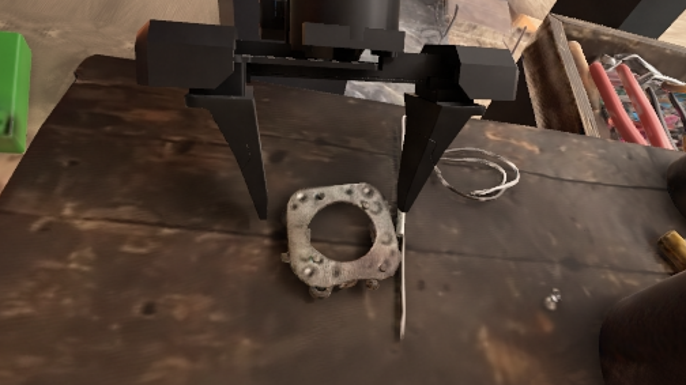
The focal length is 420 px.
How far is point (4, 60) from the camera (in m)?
0.57
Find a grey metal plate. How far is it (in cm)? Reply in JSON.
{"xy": [324, 196], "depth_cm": 25.0}
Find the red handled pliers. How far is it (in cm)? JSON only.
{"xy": [660, 136], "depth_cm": 47.6}
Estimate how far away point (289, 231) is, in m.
0.23
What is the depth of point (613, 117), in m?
0.48
